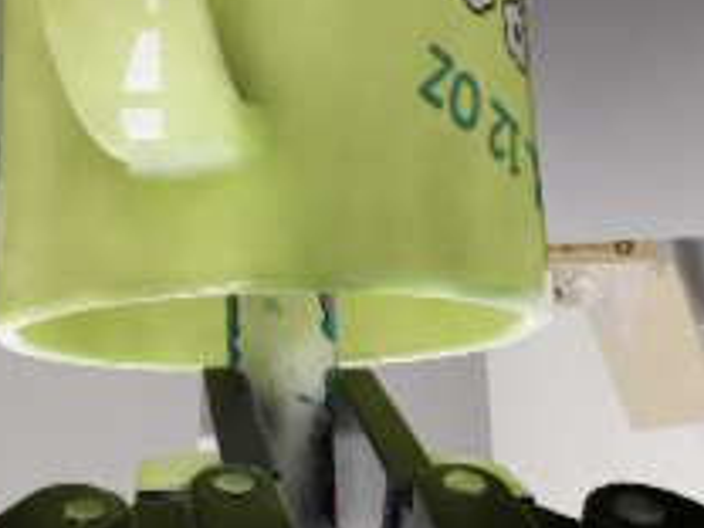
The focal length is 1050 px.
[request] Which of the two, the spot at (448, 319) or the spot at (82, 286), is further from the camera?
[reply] the spot at (448, 319)
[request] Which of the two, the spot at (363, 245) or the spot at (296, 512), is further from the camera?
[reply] the spot at (296, 512)
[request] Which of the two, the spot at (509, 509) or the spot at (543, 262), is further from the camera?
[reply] the spot at (543, 262)
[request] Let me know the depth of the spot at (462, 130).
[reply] 142 mm
